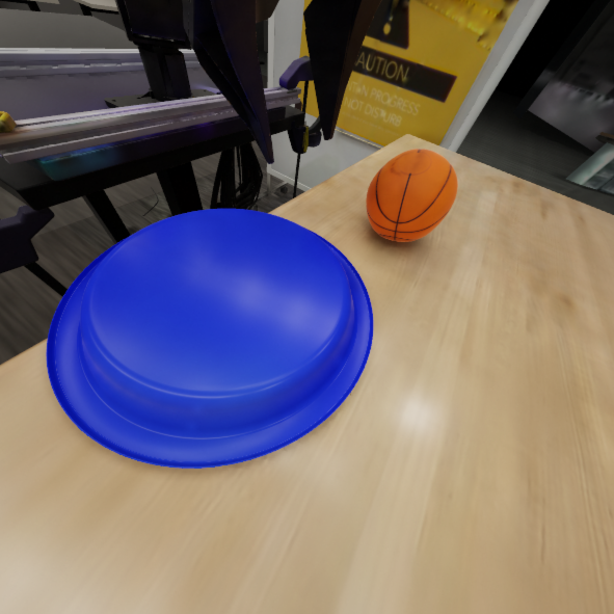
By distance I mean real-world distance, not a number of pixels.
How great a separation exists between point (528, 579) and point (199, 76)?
86.1 cm

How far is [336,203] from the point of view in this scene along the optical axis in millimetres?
287

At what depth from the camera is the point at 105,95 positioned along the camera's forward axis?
37.5cm

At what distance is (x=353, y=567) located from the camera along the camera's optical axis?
99 mm

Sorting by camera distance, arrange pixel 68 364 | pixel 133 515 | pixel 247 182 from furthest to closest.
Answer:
pixel 247 182 → pixel 68 364 → pixel 133 515

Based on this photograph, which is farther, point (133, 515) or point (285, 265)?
point (285, 265)

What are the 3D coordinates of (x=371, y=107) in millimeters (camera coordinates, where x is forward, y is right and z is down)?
(1208, 362, -1110)

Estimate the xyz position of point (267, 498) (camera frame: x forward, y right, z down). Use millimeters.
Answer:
(110, -19, 95)

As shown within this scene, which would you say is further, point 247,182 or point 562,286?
point 247,182

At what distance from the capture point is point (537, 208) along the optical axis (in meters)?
0.384

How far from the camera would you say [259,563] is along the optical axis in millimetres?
97

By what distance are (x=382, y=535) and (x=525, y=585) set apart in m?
0.072

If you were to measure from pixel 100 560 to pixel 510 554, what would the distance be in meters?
0.191

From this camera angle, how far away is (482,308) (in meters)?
0.212

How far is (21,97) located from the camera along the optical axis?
325 millimetres

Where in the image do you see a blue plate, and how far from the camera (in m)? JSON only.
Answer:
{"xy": [174, 365], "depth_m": 0.116}

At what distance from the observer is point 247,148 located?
56.8cm

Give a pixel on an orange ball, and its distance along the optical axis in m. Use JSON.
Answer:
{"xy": [409, 208], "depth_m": 0.200}

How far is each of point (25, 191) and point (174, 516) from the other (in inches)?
14.84
